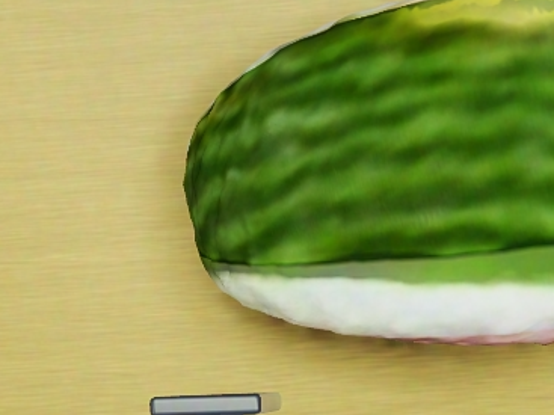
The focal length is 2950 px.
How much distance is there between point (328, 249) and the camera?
51.06 inches

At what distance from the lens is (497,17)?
1.308 meters

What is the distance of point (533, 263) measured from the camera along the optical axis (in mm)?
1271

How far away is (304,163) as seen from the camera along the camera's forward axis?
1.305m

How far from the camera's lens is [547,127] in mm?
1274

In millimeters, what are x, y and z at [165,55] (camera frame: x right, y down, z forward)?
(-54, -74, 1435)

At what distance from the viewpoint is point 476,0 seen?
4.332 ft

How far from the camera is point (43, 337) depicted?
1429 mm

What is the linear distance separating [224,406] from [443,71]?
1.638ft

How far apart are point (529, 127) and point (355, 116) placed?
0.078 m

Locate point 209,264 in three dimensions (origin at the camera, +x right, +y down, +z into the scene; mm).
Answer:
(-32, 27, 1375)

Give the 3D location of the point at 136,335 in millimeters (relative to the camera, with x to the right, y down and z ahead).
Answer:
(-68, 62, 1427)

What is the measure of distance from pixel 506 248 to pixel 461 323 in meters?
0.045

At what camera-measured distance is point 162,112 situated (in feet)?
4.703

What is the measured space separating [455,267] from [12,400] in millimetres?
264

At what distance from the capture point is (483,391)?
4.655ft
